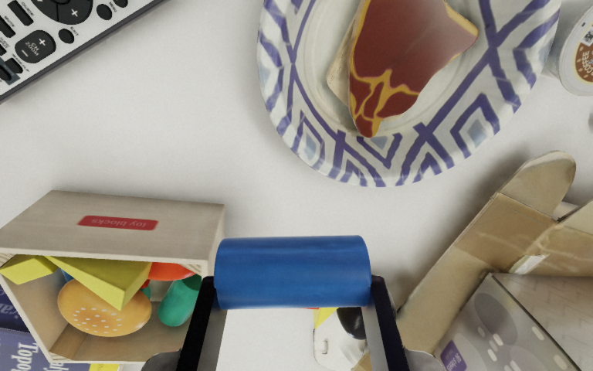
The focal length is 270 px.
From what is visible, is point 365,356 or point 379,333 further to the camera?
point 365,356

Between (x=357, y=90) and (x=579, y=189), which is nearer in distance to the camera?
(x=357, y=90)

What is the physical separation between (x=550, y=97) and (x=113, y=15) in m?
0.275

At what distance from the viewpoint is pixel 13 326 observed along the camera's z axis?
23.2cm

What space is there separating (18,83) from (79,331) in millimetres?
209

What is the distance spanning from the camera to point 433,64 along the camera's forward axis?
0.514ft

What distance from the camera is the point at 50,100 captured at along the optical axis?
176mm

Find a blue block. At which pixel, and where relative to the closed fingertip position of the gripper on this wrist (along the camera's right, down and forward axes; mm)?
[282,286], offset (-4, -1, -15)

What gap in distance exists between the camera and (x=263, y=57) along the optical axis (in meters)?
0.133

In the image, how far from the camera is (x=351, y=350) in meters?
0.343

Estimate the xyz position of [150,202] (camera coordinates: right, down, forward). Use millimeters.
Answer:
(-114, 13, 213)

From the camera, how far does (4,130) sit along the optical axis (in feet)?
0.605

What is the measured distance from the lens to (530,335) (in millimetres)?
173

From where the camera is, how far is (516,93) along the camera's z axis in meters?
0.149

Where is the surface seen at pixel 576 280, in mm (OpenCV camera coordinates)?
(215, 73, 208)

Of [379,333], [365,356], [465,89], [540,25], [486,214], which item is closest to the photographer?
[379,333]

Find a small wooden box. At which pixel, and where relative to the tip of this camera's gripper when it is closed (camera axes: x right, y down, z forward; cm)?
[194, 246], offset (-6.6, 0.1, 6.3)

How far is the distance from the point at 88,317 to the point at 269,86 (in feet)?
0.736

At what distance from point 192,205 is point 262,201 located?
5.5 cm
